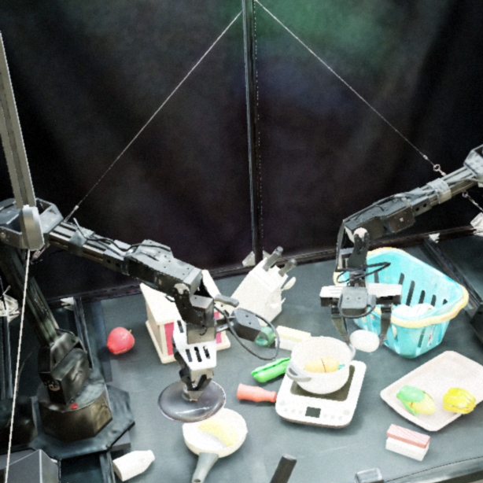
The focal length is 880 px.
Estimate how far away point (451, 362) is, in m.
1.831
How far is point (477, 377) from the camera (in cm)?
179.1
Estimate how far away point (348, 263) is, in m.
1.585
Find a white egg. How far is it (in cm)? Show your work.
Position in the image: (371, 343)
Edges: (349, 336), (379, 344)
Size in pixels = √((379 - 349)² + (344 - 336)²) = 31 px
Real size ≈ 5.9 cm
Distance from the camera = focal length × real size / size in pixels = 880 × 5.9 / 31 = 167.5 cm
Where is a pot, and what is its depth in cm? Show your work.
Position in the image: (309, 379)
Edges: (291, 355), (349, 374)
Size in pixels = √((349 - 291)² + (374 - 355)²) = 61 px
Real size ≈ 11.7 cm
Distance from the camera = focal length × real size / size in pixels = 880 × 11.7 / 61 = 168.8 cm
